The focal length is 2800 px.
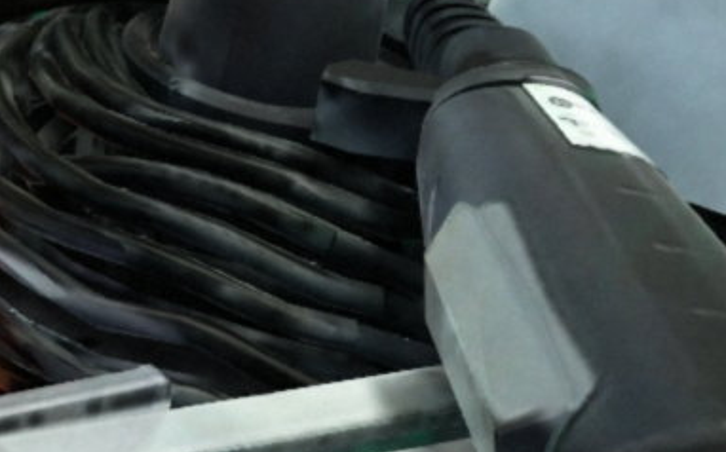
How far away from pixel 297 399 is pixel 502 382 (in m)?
0.05

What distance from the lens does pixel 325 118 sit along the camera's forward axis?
518mm

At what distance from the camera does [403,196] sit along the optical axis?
0.54 m

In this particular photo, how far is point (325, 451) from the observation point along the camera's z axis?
45.4 cm

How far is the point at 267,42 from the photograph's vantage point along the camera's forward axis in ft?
1.77

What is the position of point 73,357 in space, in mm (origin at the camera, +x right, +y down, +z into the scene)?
(-51, 23, 495)

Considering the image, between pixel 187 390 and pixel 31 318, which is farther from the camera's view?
pixel 31 318

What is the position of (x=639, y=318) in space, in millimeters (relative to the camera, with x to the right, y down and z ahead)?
(41, 14, 416)

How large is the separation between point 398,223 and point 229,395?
0.167ft

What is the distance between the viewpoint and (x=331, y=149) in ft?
1.77

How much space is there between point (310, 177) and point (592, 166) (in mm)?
73

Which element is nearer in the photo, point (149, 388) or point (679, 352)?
point (679, 352)

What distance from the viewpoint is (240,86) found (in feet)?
1.79

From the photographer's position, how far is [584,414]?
39.5 centimetres

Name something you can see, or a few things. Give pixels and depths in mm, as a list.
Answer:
- coiled black cable (14, 109): 545 mm

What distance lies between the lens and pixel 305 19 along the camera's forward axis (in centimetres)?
54.0

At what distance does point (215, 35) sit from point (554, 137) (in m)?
0.09

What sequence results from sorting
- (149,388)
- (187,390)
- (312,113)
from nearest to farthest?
(149,388) < (187,390) < (312,113)
